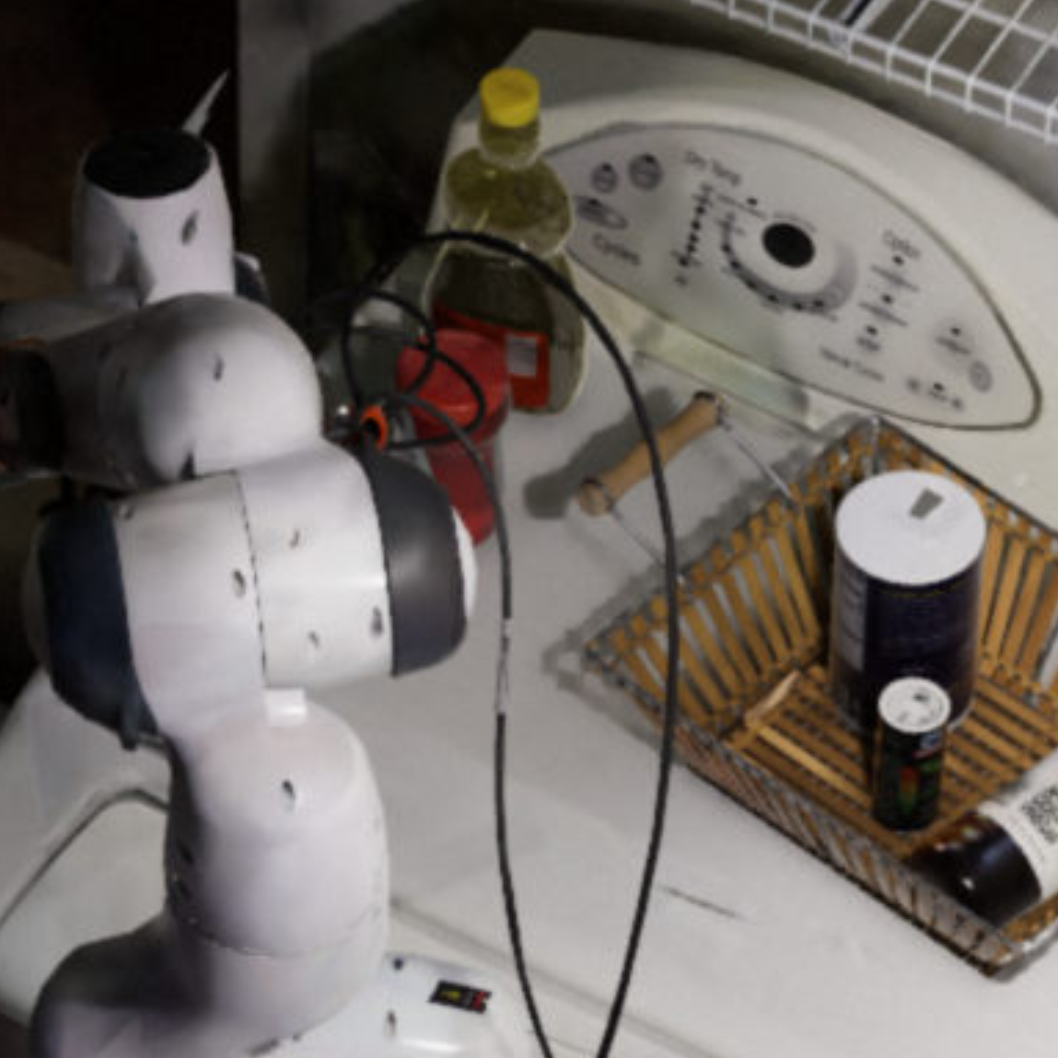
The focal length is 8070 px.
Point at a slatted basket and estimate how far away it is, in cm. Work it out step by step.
Position in the image: (973, 780)
Edges: (826, 865), (1049, 526)
Apparent size = √((1049 − 826)² + (865 − 526)²) = 406 px
Real size ≈ 24.2 cm
Depth = focal length × real size ÷ apparent size = 8070 × 24.2 ÷ 406 = 481.0 cm
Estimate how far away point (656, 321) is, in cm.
480.1
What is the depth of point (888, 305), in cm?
473.0
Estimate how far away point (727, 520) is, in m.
4.73
